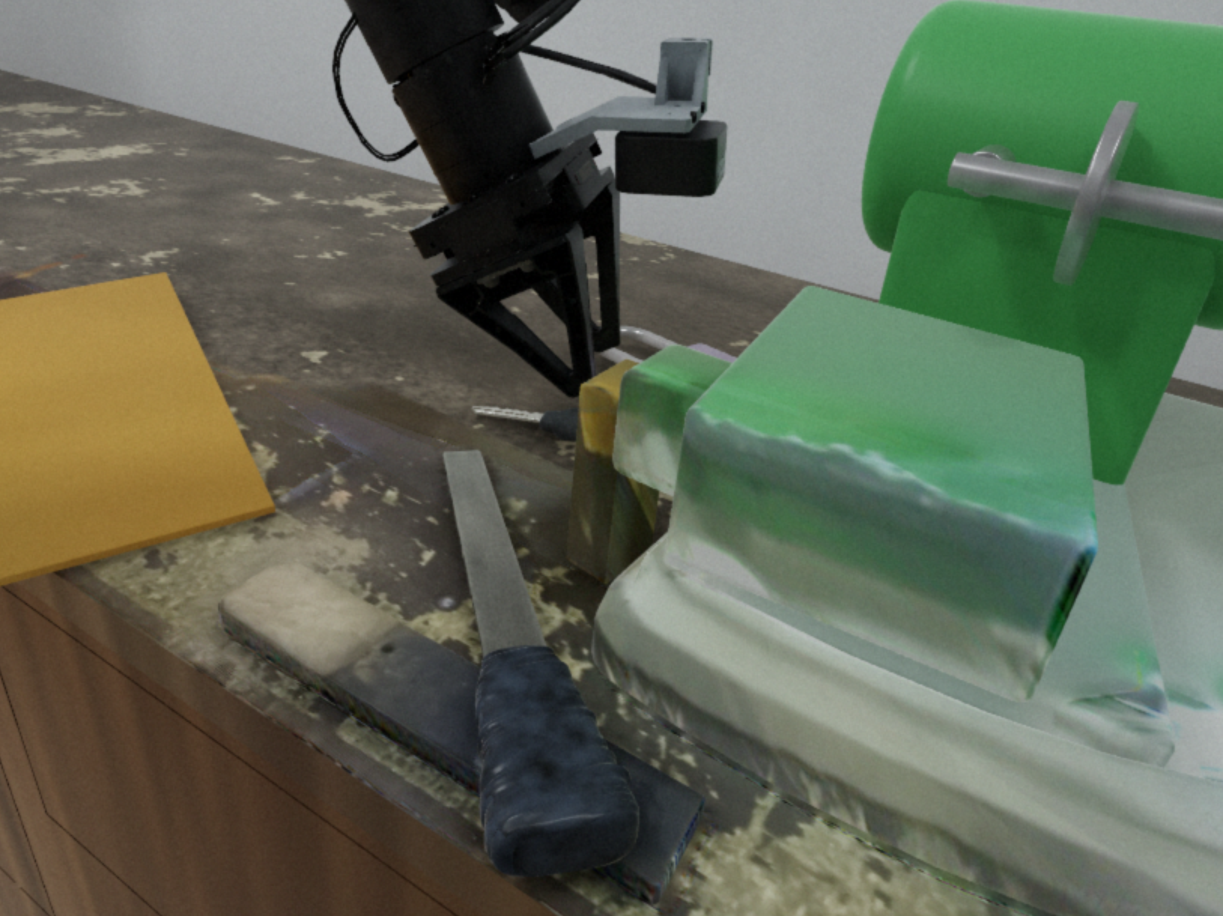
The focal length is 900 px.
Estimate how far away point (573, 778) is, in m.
0.235
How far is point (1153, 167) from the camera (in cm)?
30.4
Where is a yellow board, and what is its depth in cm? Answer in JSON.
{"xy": [89, 405], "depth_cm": 44.1}
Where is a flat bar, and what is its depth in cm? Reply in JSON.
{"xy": [339, 649], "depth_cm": 30.1}
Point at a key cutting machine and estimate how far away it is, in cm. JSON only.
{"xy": [921, 560], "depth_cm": 23.9}
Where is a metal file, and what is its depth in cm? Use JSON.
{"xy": [527, 706], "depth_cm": 26.1}
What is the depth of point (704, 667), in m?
0.278
